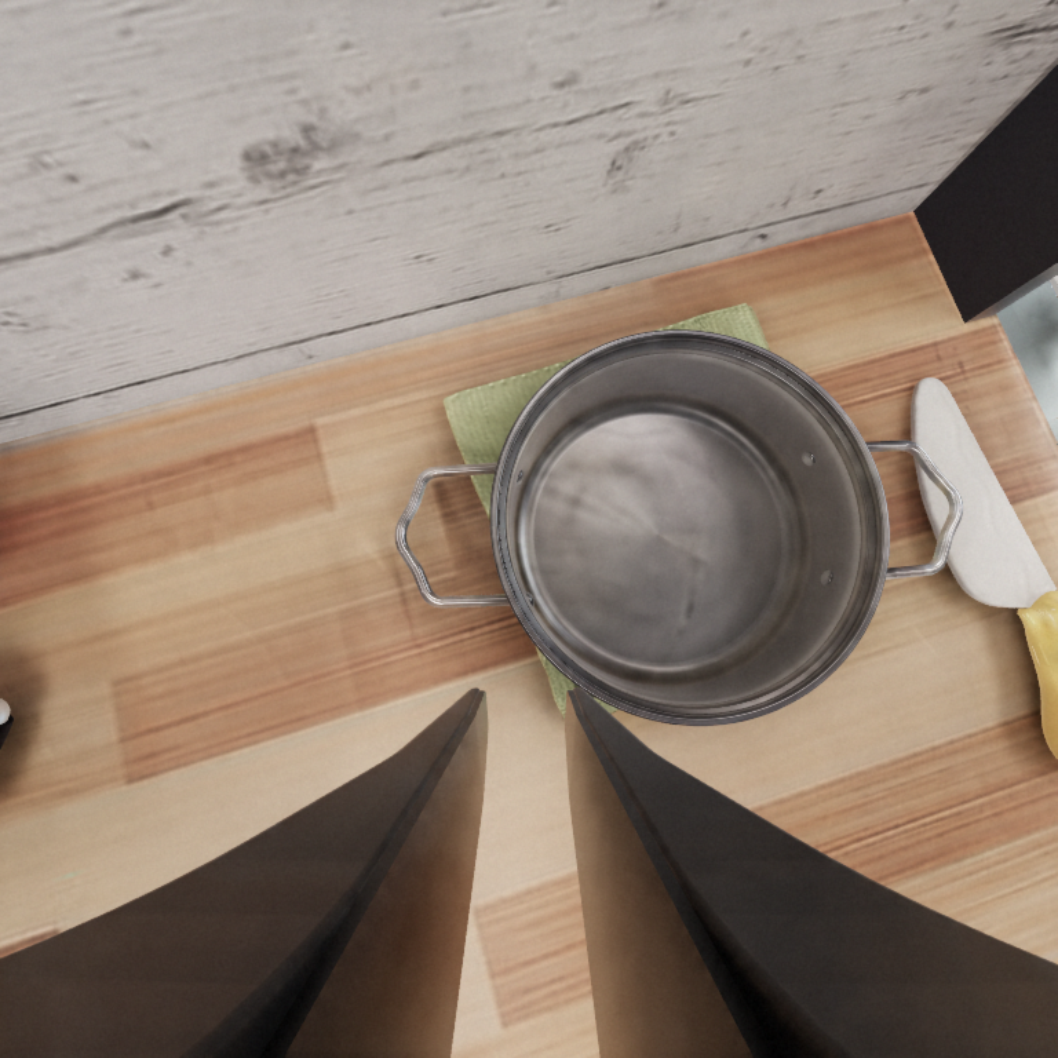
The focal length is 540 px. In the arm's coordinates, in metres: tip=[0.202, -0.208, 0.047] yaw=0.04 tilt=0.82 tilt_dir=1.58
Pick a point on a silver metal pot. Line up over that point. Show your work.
Silver metal pot: pixel (752, 510)
Where the gripper would land: (520, 674)
Offset right in the picture: about 0.070 m
Offset up in the picture: about 0.049 m
Picture right, in the arm's axes = (cos(yaw), sin(yaw)) = (cos(0.04), sin(0.04)) = (0.999, 0.040)
Picture up, in the arm's axes = (-sin(yaw), cos(yaw)) = (-0.040, 0.999)
Move = offset right * picture right + offset up * picture up = 0.070 * (0.999, 0.040) + 0.049 * (-0.040, 0.999) = (0.068, 0.052) m
New position = tip + move = (0.202, -0.208) + (0.068, 0.052) = (0.270, -0.156) m
Length of the move = sqrt(0.068^2 + 0.052^2) = 0.086 m
Already lined up (within 0.02 m)? 0.086 >= 0.02, so no
